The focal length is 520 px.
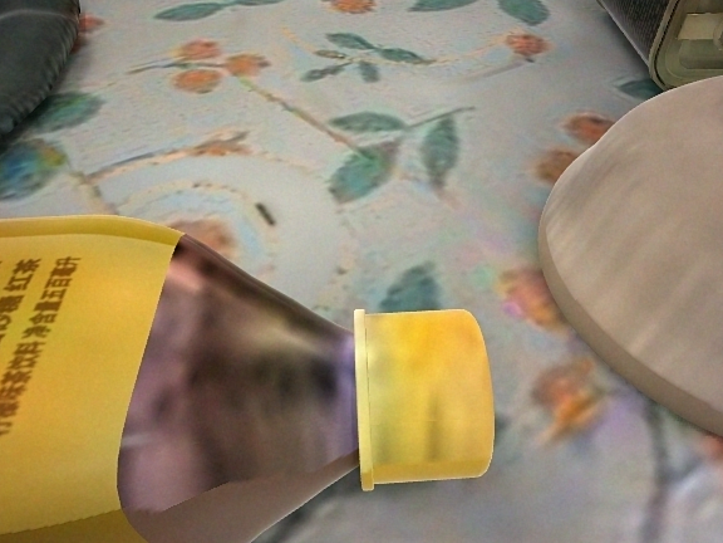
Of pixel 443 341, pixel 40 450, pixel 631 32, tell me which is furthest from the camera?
pixel 631 32

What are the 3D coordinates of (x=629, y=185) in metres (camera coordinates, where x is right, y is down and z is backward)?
(0.066, -0.021, -0.125)

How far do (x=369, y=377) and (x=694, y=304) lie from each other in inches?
3.04

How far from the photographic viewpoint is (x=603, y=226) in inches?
5.10

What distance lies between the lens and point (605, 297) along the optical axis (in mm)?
127

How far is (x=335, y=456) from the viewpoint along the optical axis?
0.085 metres

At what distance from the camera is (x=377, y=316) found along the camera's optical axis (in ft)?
0.312

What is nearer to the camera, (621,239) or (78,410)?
(78,410)

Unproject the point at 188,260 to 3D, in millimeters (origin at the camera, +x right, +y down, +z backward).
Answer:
(-29, -2, -89)

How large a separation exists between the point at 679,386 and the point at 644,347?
11mm

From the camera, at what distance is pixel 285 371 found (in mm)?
82

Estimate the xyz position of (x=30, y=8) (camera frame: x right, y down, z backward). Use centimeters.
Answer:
(-15.8, -12.6, -25.5)

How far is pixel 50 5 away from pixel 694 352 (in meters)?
0.313

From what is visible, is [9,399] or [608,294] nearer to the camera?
[9,399]

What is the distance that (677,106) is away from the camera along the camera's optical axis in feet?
0.430

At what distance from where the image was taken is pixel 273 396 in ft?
0.260

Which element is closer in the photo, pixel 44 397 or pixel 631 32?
pixel 44 397

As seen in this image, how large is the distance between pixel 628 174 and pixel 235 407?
10.8 centimetres

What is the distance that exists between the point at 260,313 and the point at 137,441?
0.090 ft

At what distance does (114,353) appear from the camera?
74mm

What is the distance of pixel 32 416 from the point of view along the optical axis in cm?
6.7

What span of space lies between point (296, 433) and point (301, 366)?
1.0cm

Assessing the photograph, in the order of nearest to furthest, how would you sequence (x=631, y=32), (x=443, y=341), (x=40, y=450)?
(x=40, y=450)
(x=443, y=341)
(x=631, y=32)
